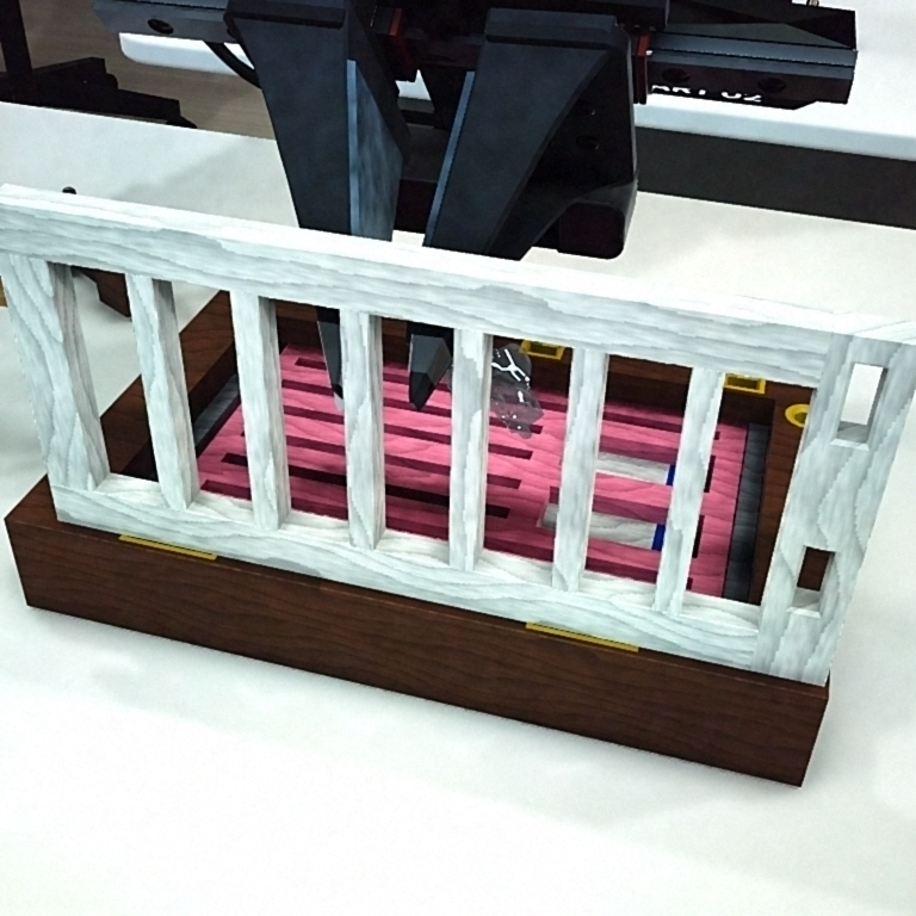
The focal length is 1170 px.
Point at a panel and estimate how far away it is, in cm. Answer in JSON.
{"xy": [736, 333], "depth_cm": 20.5}
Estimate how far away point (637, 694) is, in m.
0.26
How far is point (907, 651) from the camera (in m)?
0.30
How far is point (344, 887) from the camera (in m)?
0.24
